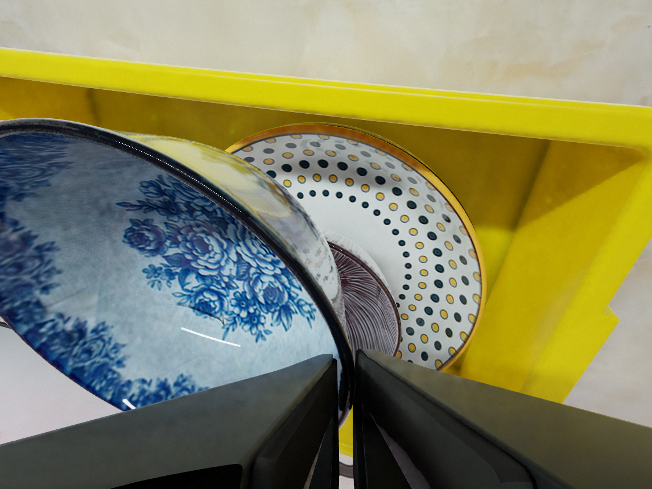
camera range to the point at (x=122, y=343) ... 5 inches.
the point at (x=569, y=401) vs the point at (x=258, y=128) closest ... The point at (x=258, y=128).
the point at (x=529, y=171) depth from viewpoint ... 7 inches.
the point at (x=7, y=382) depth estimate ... 19 inches.
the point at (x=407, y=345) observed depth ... 9 inches.
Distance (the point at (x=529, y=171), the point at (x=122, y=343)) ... 9 inches.
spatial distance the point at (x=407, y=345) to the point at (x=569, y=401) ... 7 inches.
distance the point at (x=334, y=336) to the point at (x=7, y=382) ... 26 inches.
